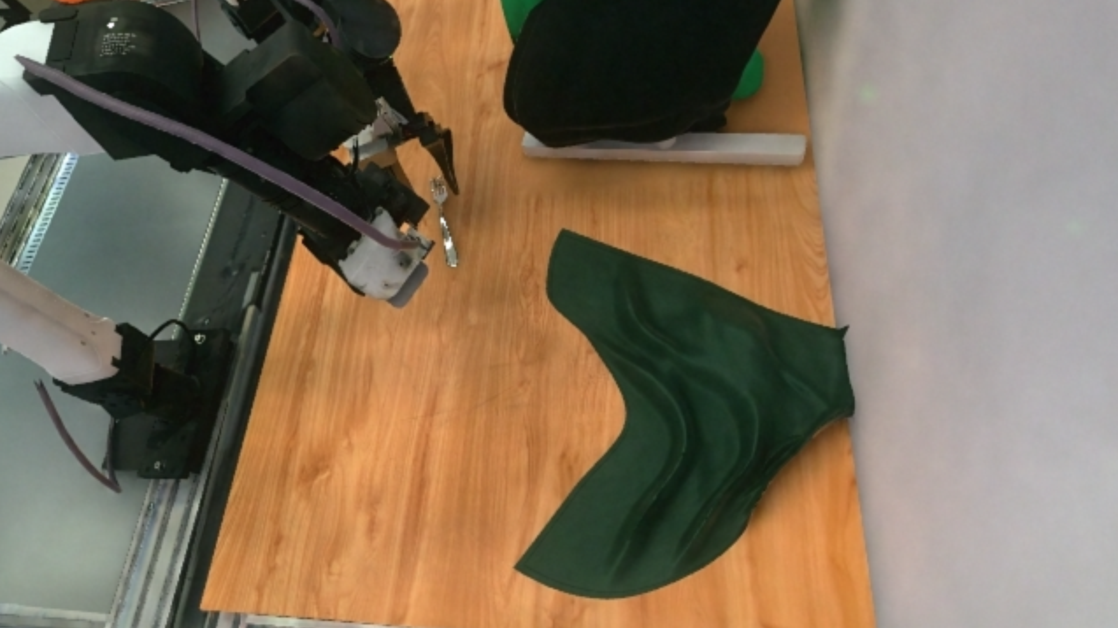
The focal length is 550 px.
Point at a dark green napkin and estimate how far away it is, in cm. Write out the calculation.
Pixel: (713, 430)
Edge pixels: (611, 599), (718, 285)
Size in the image = sqrt((718 - 611)**2 + (599 - 285)**2) = 332 px
True size ~ 35.0 cm
Depth = focal length * true size / size in the image = 550 * 35.0 / 332 = 58.0 cm
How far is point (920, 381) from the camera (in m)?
0.369
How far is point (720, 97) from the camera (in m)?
0.592
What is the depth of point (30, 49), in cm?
31.0
